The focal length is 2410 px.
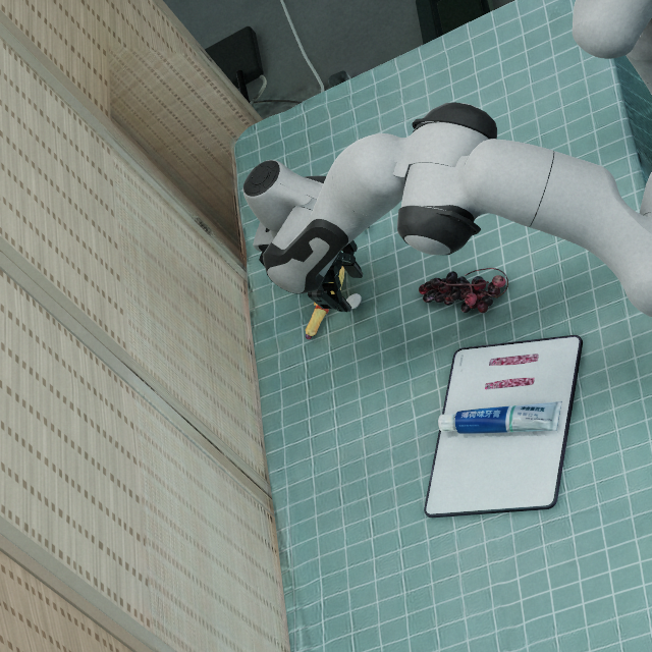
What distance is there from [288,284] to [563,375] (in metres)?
0.445

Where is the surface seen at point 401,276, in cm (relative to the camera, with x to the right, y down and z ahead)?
(12.6, -8.2, 399.2)

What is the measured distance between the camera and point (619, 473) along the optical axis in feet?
11.678

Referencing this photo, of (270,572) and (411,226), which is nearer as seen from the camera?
(411,226)

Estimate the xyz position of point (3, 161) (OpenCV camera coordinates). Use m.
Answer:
(-0.472, -0.241, 3.528)

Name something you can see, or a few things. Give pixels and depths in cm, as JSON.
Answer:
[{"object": "small whiteboard", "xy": [466, 458], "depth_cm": 371.1}]

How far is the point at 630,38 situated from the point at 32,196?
0.912 metres

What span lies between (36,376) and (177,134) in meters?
0.961

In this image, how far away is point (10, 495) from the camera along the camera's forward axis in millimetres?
3149

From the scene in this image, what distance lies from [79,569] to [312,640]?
56.5 centimetres

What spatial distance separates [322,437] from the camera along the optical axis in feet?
12.772

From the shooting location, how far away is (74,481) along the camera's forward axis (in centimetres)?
331.8

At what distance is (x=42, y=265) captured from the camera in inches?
137.76

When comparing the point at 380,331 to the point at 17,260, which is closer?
the point at 17,260

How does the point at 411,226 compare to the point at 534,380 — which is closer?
the point at 411,226

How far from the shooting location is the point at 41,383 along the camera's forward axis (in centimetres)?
334.1

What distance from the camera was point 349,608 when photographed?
12.075 feet

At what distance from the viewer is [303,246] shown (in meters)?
3.572
